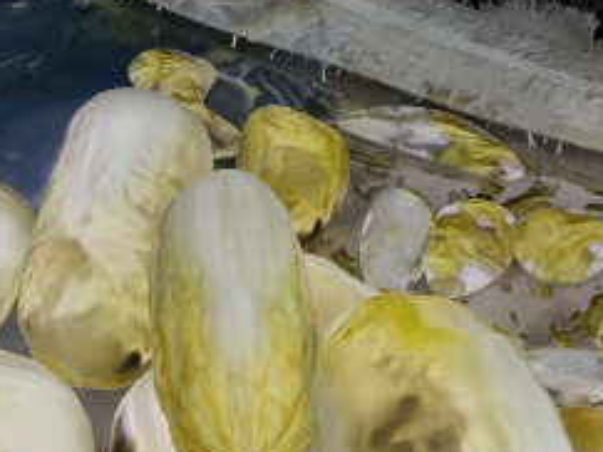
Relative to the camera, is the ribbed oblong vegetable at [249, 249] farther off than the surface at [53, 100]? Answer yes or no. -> No.
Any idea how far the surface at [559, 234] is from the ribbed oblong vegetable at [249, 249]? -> Close to 21.2 centimeters.
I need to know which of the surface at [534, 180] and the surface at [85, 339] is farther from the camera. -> The surface at [534, 180] lies farther out.
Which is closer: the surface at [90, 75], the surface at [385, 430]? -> The surface at [385, 430] is nearer.
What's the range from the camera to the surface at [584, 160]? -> I'd say 76.8 centimeters.
